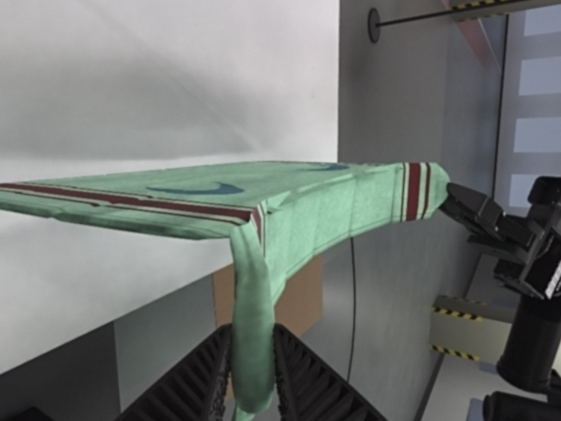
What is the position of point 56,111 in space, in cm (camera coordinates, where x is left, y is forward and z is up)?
(22.0, 36.7, 9.7)

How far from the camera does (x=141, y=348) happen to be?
1.490m

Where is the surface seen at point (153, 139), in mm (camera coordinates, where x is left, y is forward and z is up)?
(159, 474, 88)

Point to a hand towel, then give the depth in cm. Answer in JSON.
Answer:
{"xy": [243, 199], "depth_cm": 23.4}

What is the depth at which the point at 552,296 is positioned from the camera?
26.68 inches

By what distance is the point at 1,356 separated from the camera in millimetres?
345

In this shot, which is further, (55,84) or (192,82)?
(192,82)

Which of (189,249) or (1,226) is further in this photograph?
(189,249)

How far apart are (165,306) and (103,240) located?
4.085ft

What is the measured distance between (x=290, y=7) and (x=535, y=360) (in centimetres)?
76.6

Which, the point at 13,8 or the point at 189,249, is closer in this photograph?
the point at 13,8

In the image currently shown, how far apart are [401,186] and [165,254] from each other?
31.3 centimetres

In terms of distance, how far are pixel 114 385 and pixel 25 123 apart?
2.904 ft

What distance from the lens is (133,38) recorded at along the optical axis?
1.426 ft

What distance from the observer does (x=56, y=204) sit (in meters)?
0.188

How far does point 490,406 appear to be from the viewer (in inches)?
29.51

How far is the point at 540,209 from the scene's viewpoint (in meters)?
0.627

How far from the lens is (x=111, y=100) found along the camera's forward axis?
0.418 m
